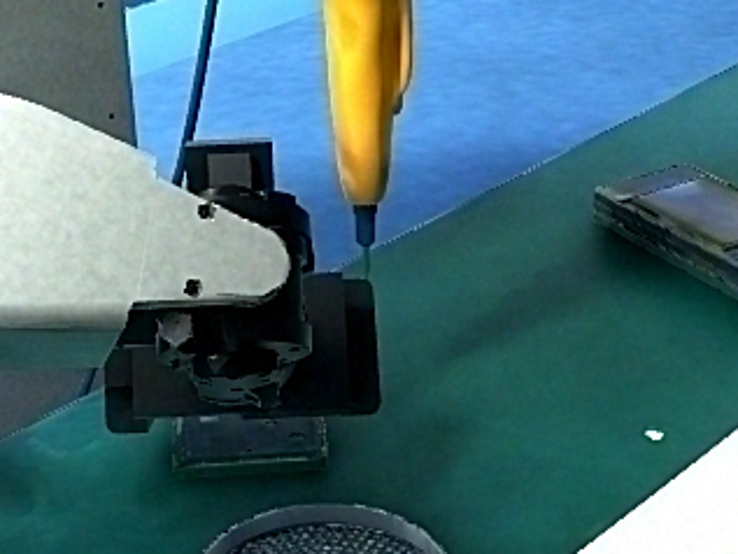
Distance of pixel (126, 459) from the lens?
834 millimeters.
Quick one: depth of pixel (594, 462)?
826 millimeters.
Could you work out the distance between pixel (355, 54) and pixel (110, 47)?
300 millimeters.
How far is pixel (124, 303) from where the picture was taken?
576 millimeters.
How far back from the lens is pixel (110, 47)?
1026 millimeters.
